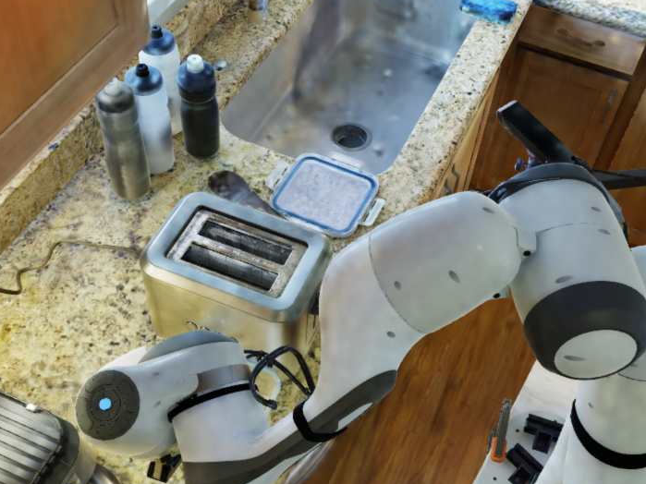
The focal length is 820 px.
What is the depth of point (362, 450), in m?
2.247
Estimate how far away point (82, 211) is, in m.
1.524
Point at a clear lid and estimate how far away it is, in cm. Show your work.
Location: (303, 200)
Edges: (271, 171), (380, 211)
Size in pixels = √((380 − 271)² + (211 − 171)²) = 116 px
Physical size ≈ 22.7 cm
Depth = focal length × physical size ÷ size in pixels = 820 × 22.7 ÷ 116 = 160.5 cm
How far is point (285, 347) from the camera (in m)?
0.912
